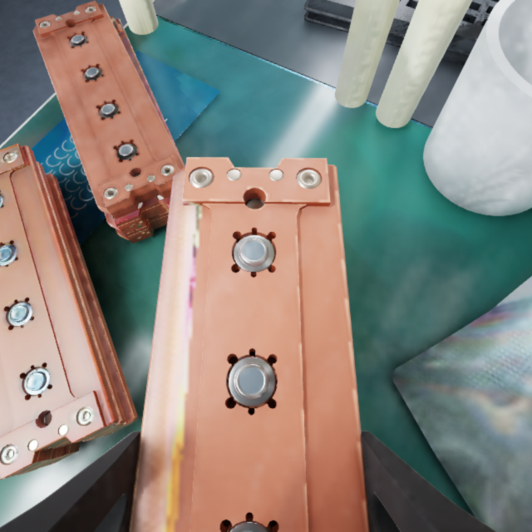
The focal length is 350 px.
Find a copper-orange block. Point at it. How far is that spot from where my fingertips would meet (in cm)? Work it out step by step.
Where the fingertips would meet: pixel (251, 449), depth ≈ 9.9 cm
Copper-orange block: pixel (75, 59), depth ≈ 26.2 cm
Forward = object depth − fingertip depth = 26.2 − 9.9 = 16.3 cm
Right of the fingertips ≈ -13.8 cm
Down from the fingertips ≈ -20.9 cm
Straight-line distance = √(forward² + right² + down²) = √(16.3² + (-13.8)² + (-20.9)²) = 29.9 cm
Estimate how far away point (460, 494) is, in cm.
19.5
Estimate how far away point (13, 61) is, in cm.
140.0
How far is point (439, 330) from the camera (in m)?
0.228
